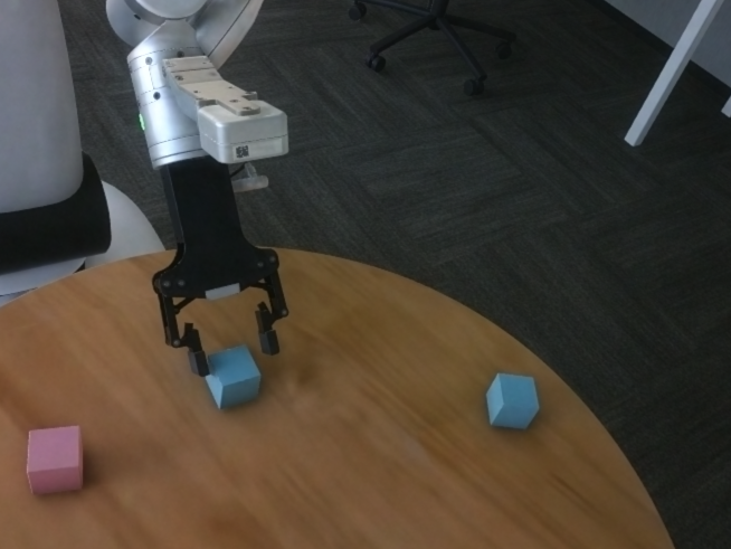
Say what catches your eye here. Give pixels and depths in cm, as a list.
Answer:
- pink building block (49,447): 46.3 cm

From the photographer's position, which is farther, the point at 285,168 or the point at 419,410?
the point at 285,168

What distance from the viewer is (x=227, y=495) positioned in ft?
1.630

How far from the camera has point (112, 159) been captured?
186.3cm

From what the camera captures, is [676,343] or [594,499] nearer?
[594,499]

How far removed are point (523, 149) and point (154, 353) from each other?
1.907m

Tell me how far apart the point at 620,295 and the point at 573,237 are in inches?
8.74

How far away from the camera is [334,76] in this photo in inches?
92.87

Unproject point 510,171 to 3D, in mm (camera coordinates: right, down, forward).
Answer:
(436, -310, 2193)

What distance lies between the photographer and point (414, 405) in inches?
22.86

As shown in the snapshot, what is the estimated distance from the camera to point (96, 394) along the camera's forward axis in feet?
1.737

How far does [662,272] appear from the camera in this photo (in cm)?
200.9

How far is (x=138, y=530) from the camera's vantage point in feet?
1.537

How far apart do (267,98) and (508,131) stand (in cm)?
77.3

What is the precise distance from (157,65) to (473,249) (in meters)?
1.484

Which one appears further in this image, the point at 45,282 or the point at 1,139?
the point at 45,282

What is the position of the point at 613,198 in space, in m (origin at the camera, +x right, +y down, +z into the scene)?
(0.752, -0.231, 2.208)

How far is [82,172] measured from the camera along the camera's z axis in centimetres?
89.4
